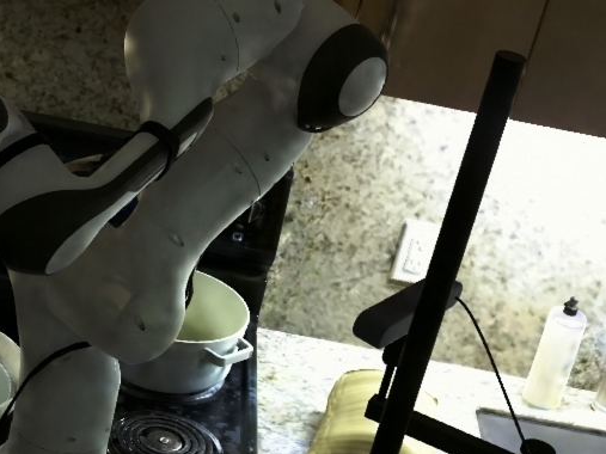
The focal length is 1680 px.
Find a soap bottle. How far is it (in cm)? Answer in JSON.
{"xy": [554, 350], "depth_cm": 289.1}
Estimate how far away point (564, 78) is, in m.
2.432
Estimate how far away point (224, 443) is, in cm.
257.7
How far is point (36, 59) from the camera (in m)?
2.795
